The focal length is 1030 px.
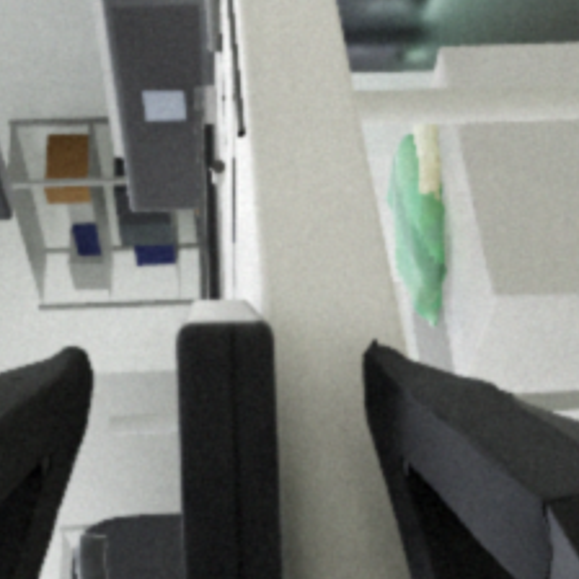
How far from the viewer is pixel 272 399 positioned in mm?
146

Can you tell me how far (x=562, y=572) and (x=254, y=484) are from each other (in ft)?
0.195

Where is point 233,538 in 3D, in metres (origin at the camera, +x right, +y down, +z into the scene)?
(-0.008, 0.035, 0.145)

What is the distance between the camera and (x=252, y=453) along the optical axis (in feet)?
0.476

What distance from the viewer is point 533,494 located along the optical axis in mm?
96

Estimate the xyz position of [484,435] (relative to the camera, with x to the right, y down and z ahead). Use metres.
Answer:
(0.021, 0.016, 0.116)

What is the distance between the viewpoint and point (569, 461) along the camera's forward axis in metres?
0.105

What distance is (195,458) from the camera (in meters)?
0.144

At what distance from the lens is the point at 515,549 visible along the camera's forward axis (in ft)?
0.334

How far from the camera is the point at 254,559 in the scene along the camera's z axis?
0.477 feet

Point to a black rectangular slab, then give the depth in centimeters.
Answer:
(241,520), 14.5 centimeters

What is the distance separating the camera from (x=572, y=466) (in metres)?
0.103
